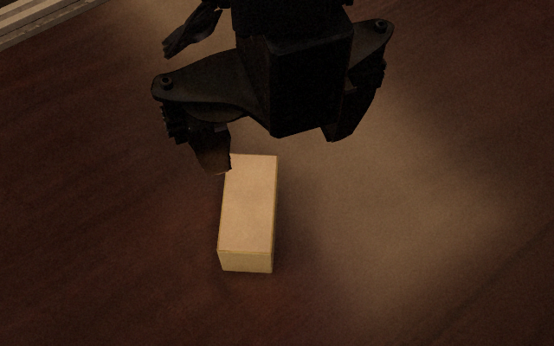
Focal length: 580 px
Q1. Find the distance between point (x=144, y=199) and the camera. Answer in mm. Reply in plain English.
A1. The camera is 345 mm from point (x=144, y=199).

Q2. I'd like the distance from the camera to point (x=365, y=261). Answer in mm. Reply in plain English.
A2. It's about 325 mm away.

Q3. i need the depth for point (x=420, y=38)
Answer in mm. Reply in plain English.
A3. Looks like 409 mm.

Q4. Let me know the depth of point (x=525, y=249). Answer in mm. Reply in plain English.
A4. Maybe 328 mm.

